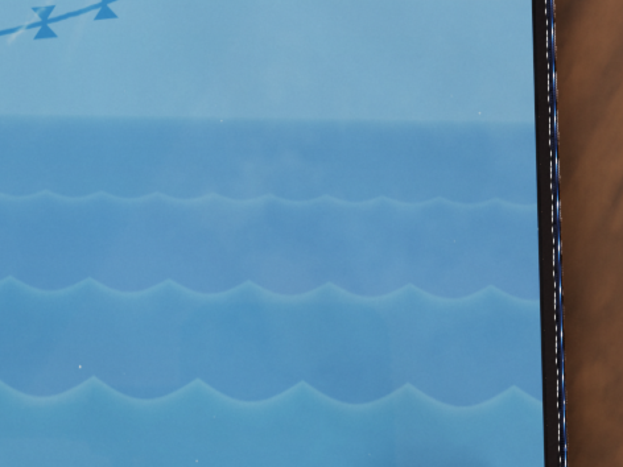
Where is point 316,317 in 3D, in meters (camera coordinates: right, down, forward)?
(0.000, 0.008, 0.119)

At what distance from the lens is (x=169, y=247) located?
0.119m

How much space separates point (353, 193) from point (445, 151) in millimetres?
11

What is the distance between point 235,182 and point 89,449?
0.100 ft

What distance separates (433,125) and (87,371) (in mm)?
43

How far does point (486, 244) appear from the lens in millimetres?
121

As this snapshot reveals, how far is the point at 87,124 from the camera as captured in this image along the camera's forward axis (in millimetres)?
120

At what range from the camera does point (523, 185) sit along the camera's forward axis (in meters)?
0.122

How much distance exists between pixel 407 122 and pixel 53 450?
4.9 cm

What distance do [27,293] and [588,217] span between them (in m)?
0.062

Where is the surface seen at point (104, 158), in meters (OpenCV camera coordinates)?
(-0.021, -0.008, 0.120)

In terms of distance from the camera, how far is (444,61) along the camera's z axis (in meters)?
0.124

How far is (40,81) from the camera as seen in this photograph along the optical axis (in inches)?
4.76

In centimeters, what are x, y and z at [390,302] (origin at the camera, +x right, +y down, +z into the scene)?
(0.8, 0.7, 12.0)

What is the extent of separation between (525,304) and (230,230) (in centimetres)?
3.1

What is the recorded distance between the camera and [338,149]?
12.2cm

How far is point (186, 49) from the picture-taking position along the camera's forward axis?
0.401 ft

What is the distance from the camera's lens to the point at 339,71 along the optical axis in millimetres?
123
